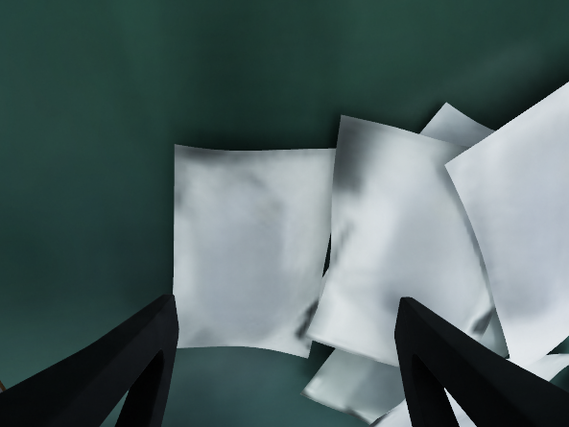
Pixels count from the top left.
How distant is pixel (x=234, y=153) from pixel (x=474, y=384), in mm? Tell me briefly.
The distance is about 90mm.

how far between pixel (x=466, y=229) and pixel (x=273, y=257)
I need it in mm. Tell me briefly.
I get 62mm.

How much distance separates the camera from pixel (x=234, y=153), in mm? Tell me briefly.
About 131mm.

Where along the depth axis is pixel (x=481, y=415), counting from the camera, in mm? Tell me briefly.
70mm.

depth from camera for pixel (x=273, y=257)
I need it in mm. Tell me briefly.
143mm.

